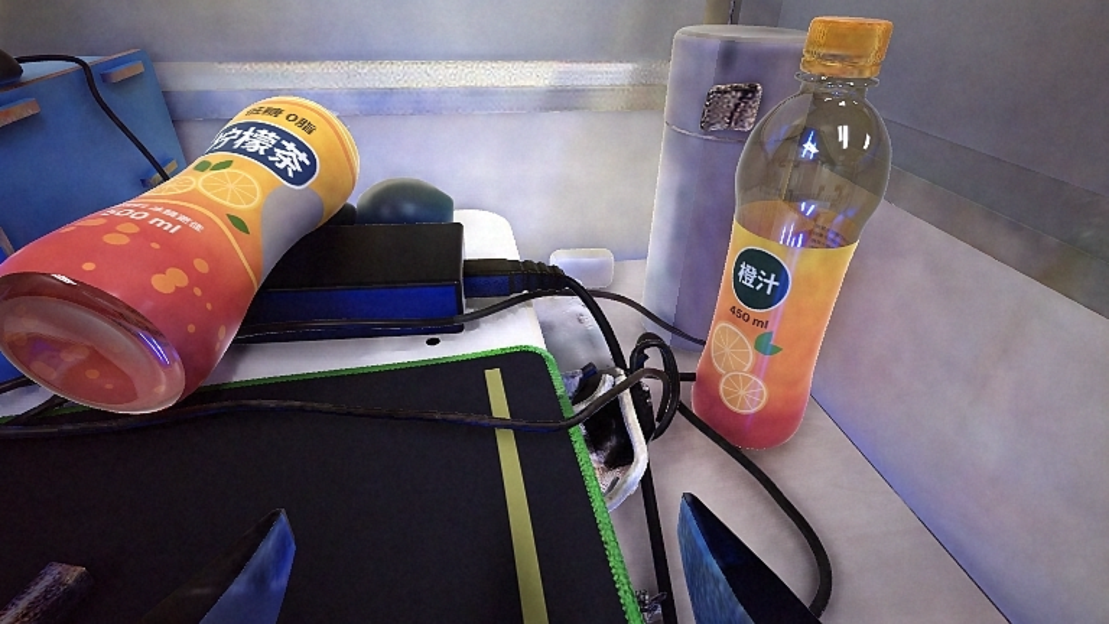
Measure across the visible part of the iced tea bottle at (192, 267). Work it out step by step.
Real size ~ 17.6 cm
Opposite edges: (23, 373), (359, 163)
Size in the image = sqrt((359 - 23)**2 + (373 - 163)**2) = 396 px
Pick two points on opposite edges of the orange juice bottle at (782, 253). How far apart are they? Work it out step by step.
Real size ~ 5.5 cm
Opposite edges: (730, 236), (844, 274)
Size in the image = sqrt((844 - 730)**2 + (274 - 236)**2) = 120 px
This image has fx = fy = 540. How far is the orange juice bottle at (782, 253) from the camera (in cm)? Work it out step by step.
Distance from the camera = focal length * real size / size in the image = 540 * 5.5 / 120 = 24.8 cm
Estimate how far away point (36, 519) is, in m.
0.187
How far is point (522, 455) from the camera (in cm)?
21.4
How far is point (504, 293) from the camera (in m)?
0.296
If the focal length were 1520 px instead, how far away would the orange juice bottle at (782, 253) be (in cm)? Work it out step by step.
Distance from the camera = focal length * real size / size in the image = 1520 * 5.5 / 120 = 69.7 cm
